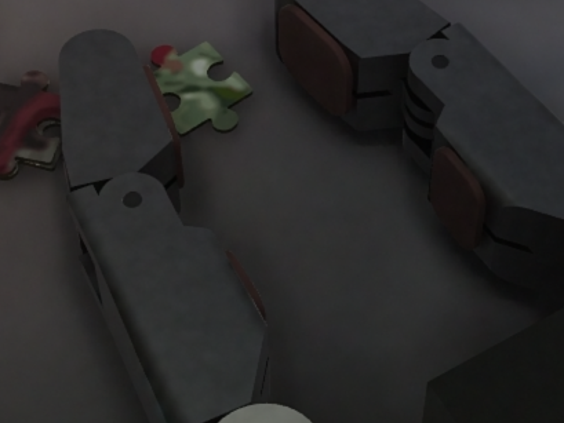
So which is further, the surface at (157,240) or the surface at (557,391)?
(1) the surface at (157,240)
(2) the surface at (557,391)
1
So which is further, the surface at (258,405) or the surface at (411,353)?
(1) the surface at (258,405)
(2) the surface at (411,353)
2
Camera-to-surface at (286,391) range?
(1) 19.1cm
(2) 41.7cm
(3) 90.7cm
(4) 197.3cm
2
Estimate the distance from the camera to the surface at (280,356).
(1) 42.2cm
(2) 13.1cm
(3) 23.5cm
1
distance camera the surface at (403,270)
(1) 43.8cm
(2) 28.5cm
1
